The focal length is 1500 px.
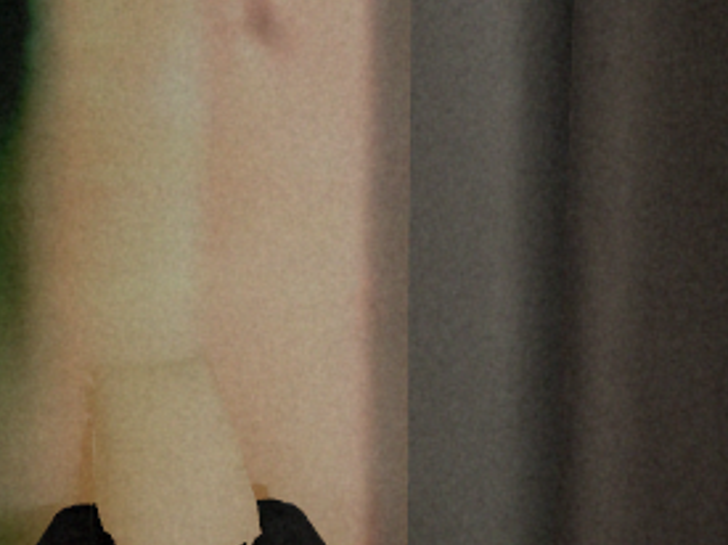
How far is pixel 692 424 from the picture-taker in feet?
0.309

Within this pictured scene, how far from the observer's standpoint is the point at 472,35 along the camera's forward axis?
101mm

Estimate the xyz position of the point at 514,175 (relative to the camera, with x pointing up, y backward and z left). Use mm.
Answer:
(7, -104, -10)

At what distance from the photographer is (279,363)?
98 millimetres

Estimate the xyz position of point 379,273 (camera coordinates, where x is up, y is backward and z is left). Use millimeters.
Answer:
(0, -99, -1)

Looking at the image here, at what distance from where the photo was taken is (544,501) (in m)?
0.110

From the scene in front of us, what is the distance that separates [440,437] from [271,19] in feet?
0.107

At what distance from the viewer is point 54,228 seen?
0.297ft

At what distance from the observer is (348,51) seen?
95 mm

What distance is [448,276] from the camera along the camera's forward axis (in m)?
0.104

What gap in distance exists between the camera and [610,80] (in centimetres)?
9.9

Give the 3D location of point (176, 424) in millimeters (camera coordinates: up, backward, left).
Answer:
(-9, -89, 11)

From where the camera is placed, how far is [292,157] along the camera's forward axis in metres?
0.095
